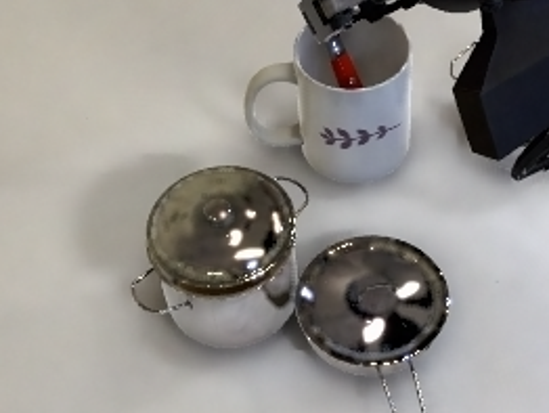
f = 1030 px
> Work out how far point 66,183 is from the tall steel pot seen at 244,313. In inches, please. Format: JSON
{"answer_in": 8.3}
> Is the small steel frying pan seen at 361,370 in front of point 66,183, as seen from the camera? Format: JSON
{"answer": true}
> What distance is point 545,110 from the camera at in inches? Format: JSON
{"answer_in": 18.8}
